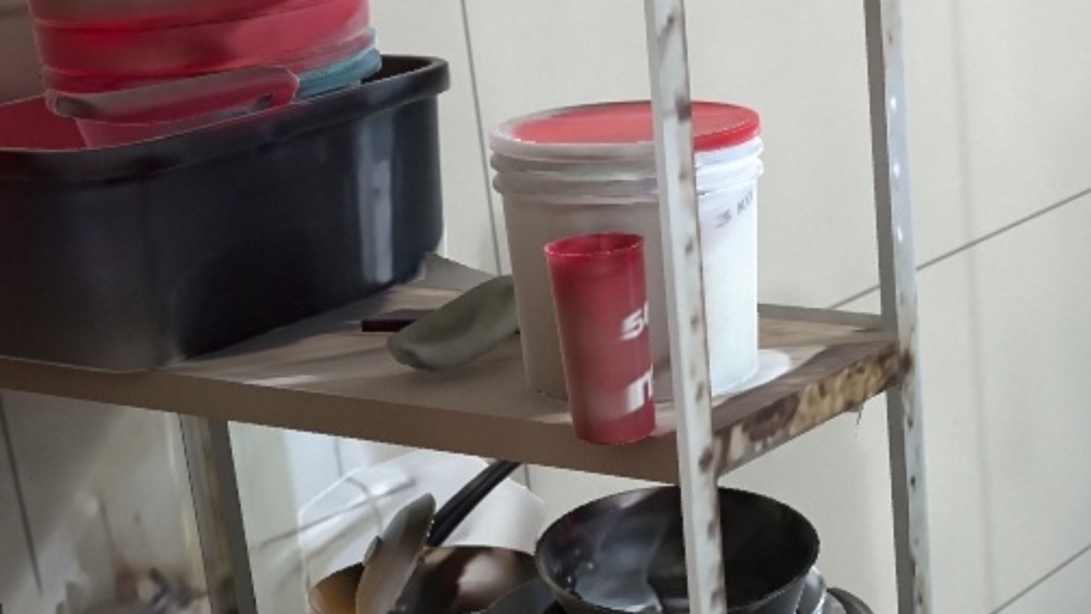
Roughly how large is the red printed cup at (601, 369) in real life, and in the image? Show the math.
Actual size ≈ 14.3 cm
Edges: (594, 234), (606, 444)
Apparent size = √((606 − 594)² + (444 − 234)²) = 210 px
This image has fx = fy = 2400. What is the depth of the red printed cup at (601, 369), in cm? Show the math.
Distance = focal length × actual size ÷ apparent size = 2400 × 14.3 ÷ 210 = 163.4 cm
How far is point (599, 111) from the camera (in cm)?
176.2
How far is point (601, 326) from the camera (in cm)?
157.5
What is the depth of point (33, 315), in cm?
192.1
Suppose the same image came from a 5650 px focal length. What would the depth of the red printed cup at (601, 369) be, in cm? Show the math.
Distance = focal length × actual size ÷ apparent size = 5650 × 14.3 ÷ 210 = 384.7 cm
